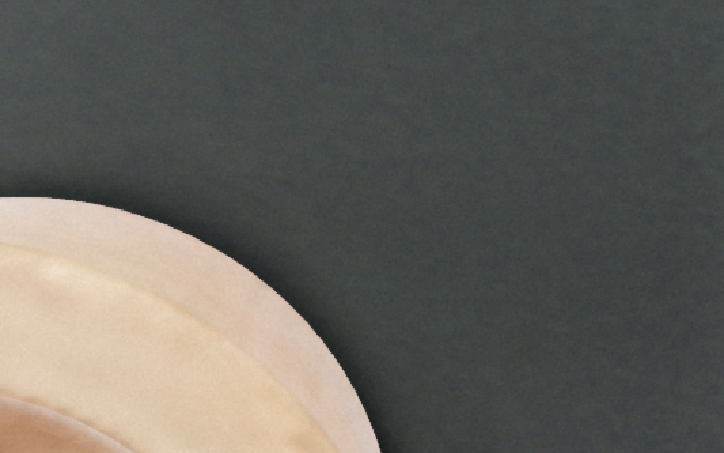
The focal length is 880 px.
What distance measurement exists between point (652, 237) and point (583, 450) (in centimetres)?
2.6

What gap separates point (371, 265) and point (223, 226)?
1.7cm

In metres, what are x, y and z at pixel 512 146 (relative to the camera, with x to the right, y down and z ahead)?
(0.017, -0.009, 0.097)

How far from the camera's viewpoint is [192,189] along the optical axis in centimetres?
9.6

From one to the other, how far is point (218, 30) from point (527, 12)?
0.033 meters

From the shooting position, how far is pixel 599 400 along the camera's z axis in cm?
10.1

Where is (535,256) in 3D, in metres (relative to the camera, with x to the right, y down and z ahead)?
(0.019, 0.003, 0.099)

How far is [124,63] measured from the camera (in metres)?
0.094

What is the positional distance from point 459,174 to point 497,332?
1.8 centimetres

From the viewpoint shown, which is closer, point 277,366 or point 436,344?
point 277,366

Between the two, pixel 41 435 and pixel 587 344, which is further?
pixel 587 344

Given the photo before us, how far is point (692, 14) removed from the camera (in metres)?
0.096

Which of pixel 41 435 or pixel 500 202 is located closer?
pixel 41 435

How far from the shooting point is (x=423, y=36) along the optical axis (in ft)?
0.312

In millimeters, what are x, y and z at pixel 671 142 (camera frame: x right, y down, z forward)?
(34, -9, 98)

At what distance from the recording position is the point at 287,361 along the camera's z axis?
7.6cm

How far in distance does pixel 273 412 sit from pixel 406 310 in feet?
0.110

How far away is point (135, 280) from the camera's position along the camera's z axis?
0.068m

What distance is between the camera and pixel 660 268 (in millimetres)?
100

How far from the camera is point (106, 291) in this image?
6.6 centimetres
